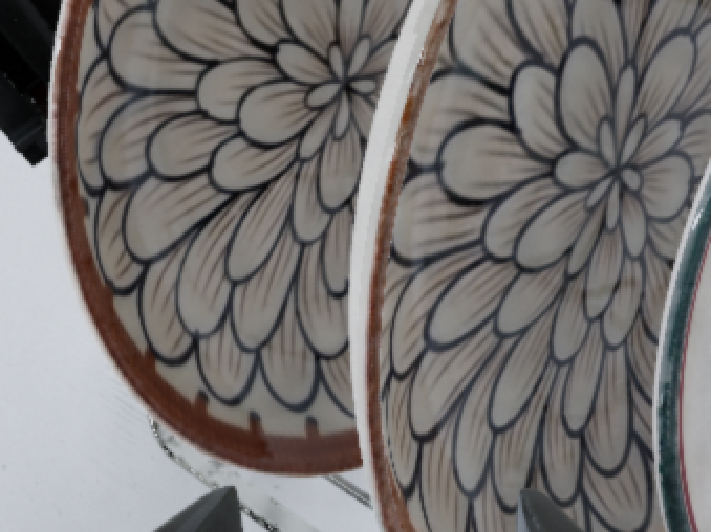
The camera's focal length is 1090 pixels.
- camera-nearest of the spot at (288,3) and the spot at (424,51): The spot at (424,51)
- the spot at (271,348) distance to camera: 303 mm
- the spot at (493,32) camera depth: 198 mm
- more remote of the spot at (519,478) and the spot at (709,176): The spot at (519,478)
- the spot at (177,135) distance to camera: 268 mm
